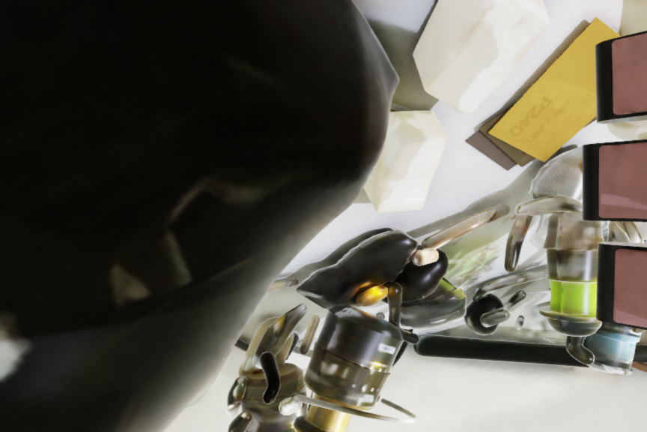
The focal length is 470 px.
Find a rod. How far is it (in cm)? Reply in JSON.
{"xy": [535, 352], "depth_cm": 47.9}
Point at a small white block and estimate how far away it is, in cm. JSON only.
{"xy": [477, 31], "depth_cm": 20.6}
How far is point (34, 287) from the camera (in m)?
0.118
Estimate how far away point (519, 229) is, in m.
0.314
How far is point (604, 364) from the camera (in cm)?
37.8
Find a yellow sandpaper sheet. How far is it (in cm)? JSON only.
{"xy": [565, 108], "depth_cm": 27.9}
